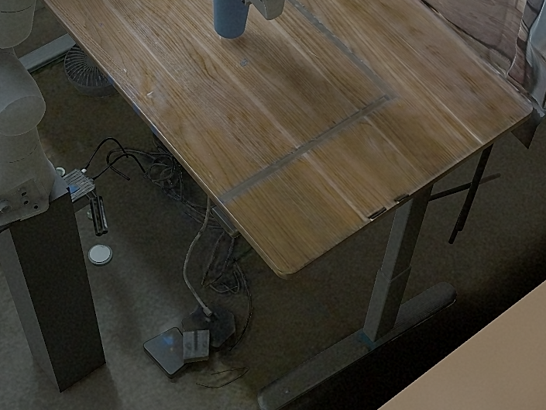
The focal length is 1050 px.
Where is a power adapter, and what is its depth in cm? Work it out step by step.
Position in the image: (167, 360)
Edges: (157, 335), (185, 368)
Span in the image = sqrt((185 - 157)^2 + (368 - 335)^2) = 43 px
Physical span ≈ 12.1 cm
Distance = focal length * physical span / span in the image = 1050 * 12.1 / 43 = 295.5 cm
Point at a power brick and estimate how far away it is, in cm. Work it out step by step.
Position in the image: (197, 348)
Edges: (196, 330), (196, 361)
Span in the image = 361 - 330 = 31 px
Physical span ≈ 8.6 cm
Distance = focal length * physical span / span in the image = 1050 * 8.6 / 31 = 291.3 cm
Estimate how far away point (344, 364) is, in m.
2.912
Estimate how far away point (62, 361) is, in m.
2.669
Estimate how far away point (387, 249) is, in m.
2.596
